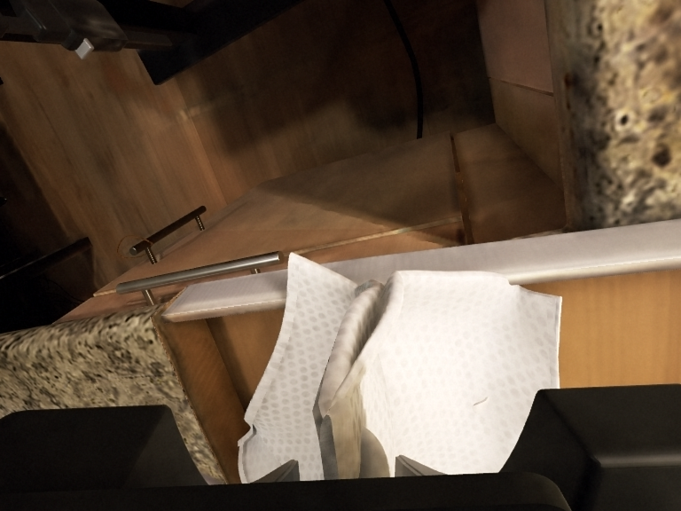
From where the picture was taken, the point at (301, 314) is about 9 inches away.
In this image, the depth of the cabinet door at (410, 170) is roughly 26 inches.
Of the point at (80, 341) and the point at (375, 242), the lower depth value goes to the point at (80, 341).
